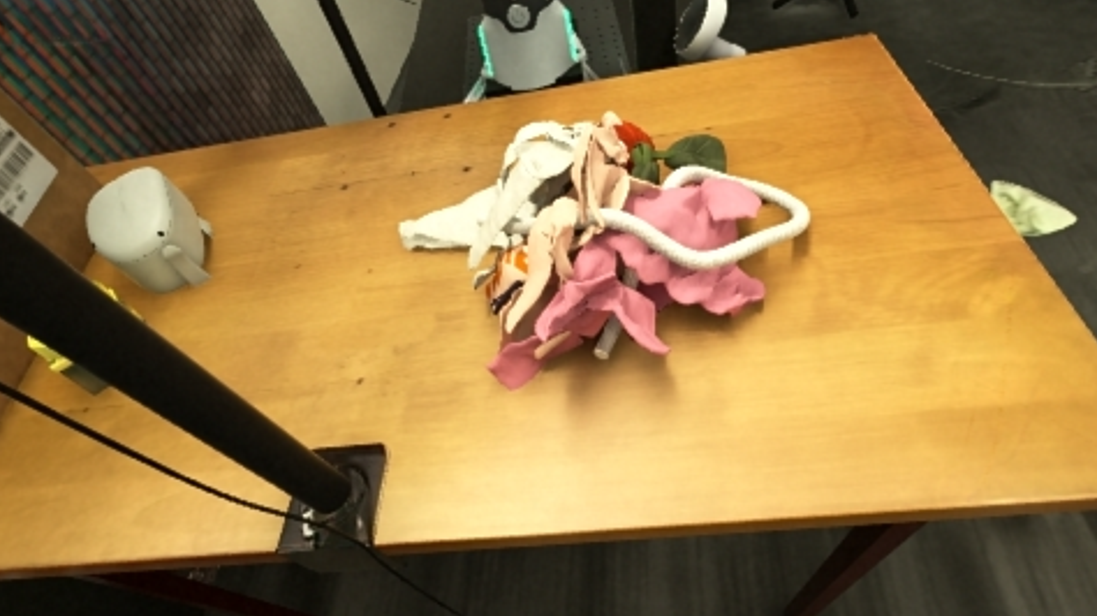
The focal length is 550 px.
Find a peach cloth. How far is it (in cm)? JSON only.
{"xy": [540, 253], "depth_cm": 41.8}
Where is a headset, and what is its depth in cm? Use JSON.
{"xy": [167, 235], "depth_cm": 59.0}
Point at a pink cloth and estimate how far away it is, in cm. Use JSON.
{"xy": [589, 290], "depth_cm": 38.7}
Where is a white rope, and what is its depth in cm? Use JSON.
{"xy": [690, 255], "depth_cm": 42.0}
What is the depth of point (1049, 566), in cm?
107.0
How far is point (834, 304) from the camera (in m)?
0.462
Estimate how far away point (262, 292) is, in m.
0.595
